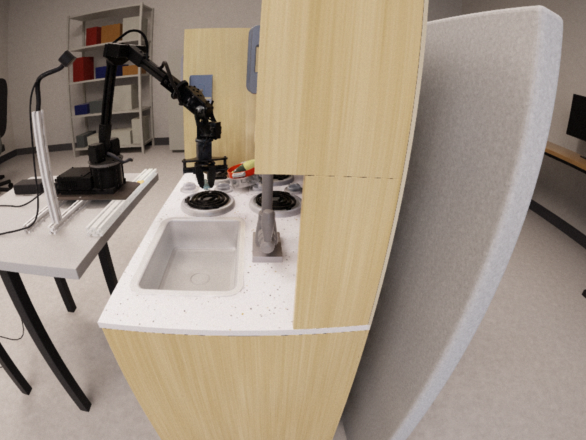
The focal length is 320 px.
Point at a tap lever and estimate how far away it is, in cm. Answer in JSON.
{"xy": [269, 216], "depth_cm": 48.7}
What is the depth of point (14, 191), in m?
0.72
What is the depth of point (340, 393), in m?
0.49
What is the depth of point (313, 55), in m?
0.26
